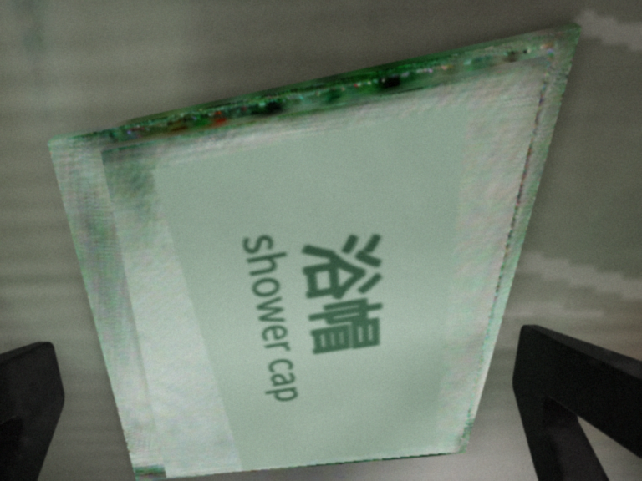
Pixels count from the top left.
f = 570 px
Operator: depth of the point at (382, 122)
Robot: 9.1 cm.
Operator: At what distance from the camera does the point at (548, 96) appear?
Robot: Estimated at 9.2 cm.
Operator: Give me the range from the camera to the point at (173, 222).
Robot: 10.2 cm or so.
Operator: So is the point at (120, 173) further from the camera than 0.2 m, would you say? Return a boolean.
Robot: false
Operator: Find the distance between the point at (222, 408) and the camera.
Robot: 12.8 cm from the camera.
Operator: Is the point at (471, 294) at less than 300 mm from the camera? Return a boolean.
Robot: true
